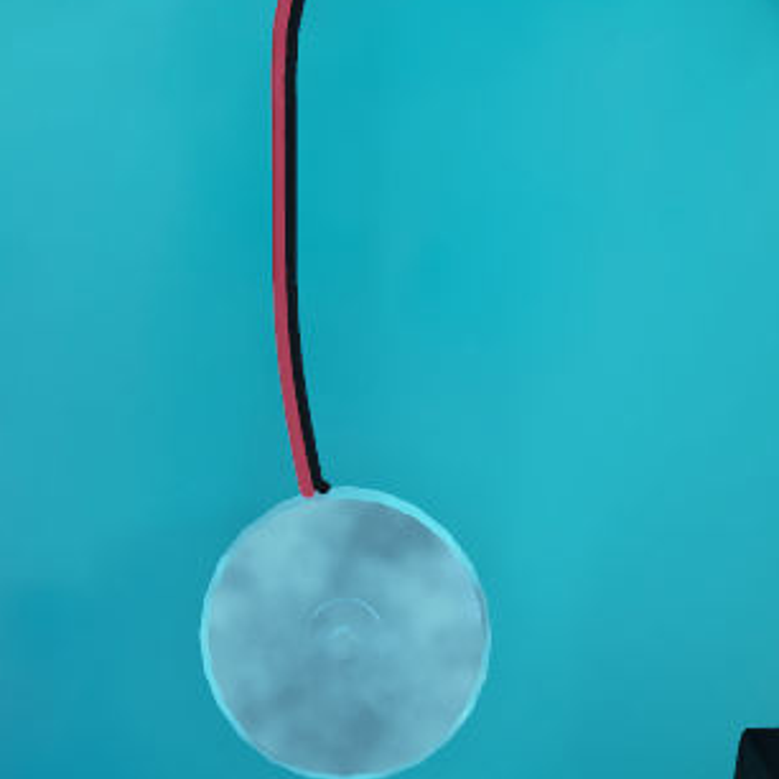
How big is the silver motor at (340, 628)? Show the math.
Physical size ≈ 2.4 cm
Edge pixels: (258, 519), (433, 753)
Apparent size = √((433 - 258)² + (753 - 519)²) = 292 px
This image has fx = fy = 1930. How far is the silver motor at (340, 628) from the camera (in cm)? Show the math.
Distance = focal length · physical size / apparent size = 1930 · 2.4 / 292 = 15.9 cm
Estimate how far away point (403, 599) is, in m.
0.158
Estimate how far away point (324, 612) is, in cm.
15.7
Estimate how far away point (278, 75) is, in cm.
13.4
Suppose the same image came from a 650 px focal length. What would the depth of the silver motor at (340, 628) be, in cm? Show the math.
Distance = focal length · physical size / apparent size = 650 · 2.4 / 292 = 5.3 cm
